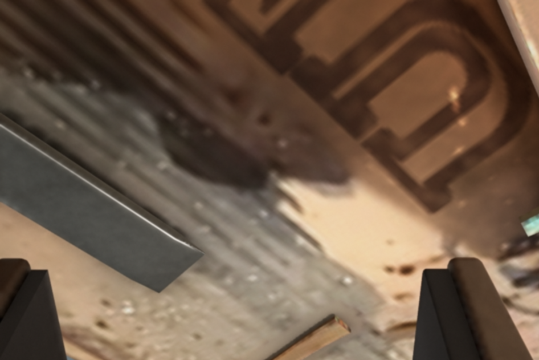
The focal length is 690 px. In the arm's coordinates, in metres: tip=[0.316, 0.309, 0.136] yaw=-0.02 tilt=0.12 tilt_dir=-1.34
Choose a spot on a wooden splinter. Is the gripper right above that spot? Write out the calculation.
Wooden splinter: at (325, 331)
Where the gripper would land: (252, 77)
Offset right in the image: about 0.019 m
Offset up in the image: about -0.080 m
Image right, in the arm's axes = (cos(yaw), sin(yaw)) = (cos(-0.02), sin(-0.02)) = (1.000, -0.020)
Image up, in the arm's axes = (-sin(yaw), cos(yaw)) = (0.020, 1.000)
Move = offset right * image right + offset up * image up = 0.019 * (1.000, -0.020) + (-0.080) * (0.020, 1.000) = (0.017, -0.080) m
Goal = tip + move = (0.316, 0.309) + (0.017, -0.080) = (0.333, 0.229) m
Length of the move = sqrt(0.017^2 + (-0.080)^2) = 0.082 m
Lined up (within 0.02 m)? 0.082 >= 0.02, so no
